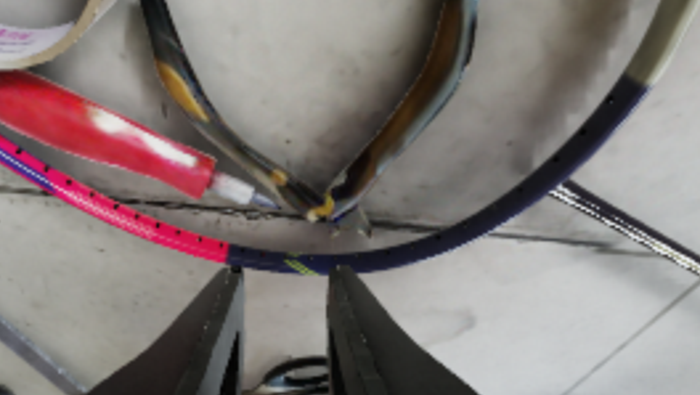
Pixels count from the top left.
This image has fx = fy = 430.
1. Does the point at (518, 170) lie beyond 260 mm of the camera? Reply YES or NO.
NO
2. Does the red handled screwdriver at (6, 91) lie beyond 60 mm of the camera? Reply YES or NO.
YES
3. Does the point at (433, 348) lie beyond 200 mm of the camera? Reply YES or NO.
YES
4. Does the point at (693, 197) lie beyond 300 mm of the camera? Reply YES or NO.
NO
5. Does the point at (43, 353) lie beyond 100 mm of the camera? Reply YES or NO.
YES
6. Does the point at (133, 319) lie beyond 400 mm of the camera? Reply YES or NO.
NO
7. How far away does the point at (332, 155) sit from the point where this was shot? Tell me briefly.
Around 164 mm.
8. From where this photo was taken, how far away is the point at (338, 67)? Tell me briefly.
About 143 mm from the camera.
